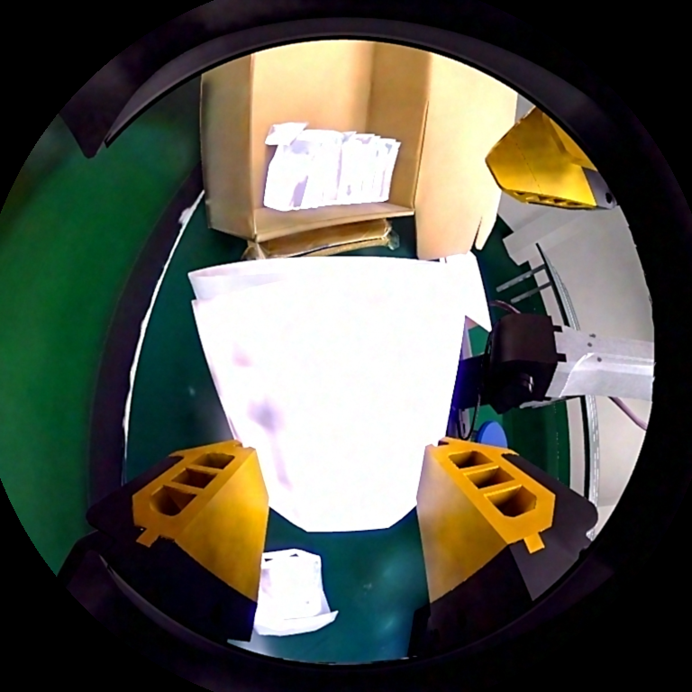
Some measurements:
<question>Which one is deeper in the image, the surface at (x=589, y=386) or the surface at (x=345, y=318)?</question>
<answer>the surface at (x=589, y=386)</answer>
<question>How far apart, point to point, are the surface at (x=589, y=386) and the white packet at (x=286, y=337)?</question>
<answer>roughly 277 mm</answer>
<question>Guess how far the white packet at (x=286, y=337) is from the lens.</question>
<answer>roughly 63 mm</answer>
